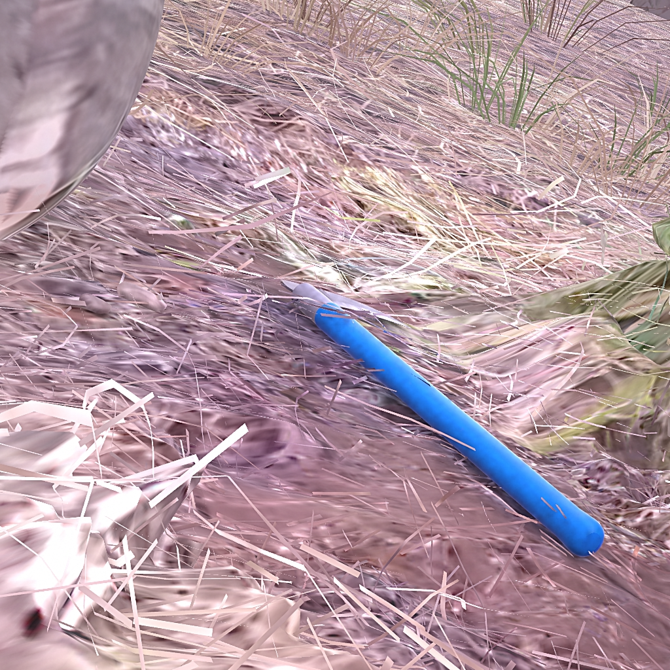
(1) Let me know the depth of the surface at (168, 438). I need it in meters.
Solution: I'd say 1.53 m.
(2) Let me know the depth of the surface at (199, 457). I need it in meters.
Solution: I'd say 1.55 m.
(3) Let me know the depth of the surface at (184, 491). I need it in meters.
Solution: I'd say 1.19 m.
